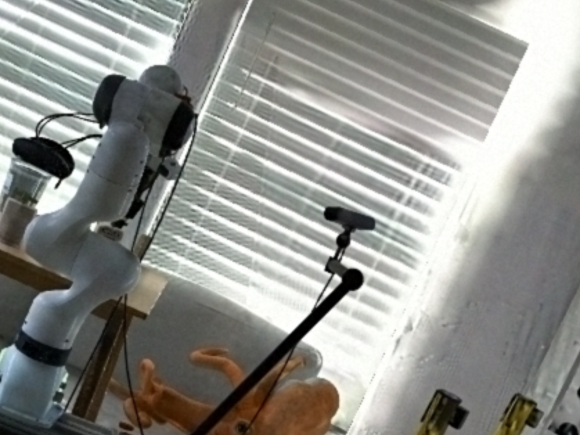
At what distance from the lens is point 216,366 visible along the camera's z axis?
4.694m

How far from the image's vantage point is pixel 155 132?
323.2 centimetres

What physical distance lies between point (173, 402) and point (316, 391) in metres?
0.423

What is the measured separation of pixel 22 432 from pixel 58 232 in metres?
0.415

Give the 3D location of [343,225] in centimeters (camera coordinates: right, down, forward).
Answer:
(12.1, 1.7, 349.9)

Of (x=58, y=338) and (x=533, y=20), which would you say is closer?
(x=58, y=338)

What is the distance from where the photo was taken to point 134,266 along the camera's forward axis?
3257 mm

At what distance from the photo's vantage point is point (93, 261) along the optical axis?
3.235m

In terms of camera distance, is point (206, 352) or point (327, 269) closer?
point (327, 269)

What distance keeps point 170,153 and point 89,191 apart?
480 mm

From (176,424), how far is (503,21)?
1604mm

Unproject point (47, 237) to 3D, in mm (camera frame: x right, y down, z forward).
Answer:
(-500, 42, 3240)

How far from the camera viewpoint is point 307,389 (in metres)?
4.550

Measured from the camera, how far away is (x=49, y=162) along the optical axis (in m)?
3.954

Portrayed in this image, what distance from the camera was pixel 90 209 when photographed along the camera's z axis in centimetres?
320.4

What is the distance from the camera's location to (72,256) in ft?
10.620
